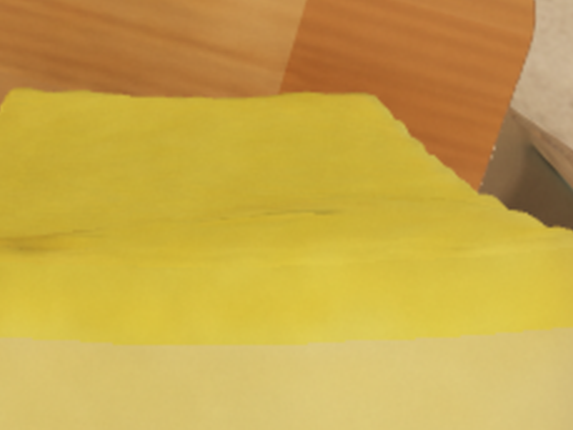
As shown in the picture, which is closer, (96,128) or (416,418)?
(416,418)

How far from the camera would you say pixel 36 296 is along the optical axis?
81 millimetres

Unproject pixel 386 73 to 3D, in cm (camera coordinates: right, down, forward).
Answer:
(1.7, -2.5, 21.5)

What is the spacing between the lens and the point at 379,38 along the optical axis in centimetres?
21.3

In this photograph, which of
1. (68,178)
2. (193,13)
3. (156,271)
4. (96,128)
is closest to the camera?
(156,271)

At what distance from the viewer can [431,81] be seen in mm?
216

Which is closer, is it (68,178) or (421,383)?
(421,383)

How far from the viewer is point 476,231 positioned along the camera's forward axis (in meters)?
0.09

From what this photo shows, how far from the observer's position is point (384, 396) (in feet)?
0.28

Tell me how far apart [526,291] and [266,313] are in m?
0.02

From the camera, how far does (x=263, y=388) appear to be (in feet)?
0.28

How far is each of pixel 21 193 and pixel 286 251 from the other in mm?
44

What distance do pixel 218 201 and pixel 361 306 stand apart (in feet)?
0.10

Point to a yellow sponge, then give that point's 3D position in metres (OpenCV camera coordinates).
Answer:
(253, 311), at (-0.002, 0.006, 0.083)

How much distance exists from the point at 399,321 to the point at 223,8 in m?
0.13

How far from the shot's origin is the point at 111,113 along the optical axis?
157mm

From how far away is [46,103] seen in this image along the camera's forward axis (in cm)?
16.7

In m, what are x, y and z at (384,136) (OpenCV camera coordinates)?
(0.012, -0.009, 0.148)
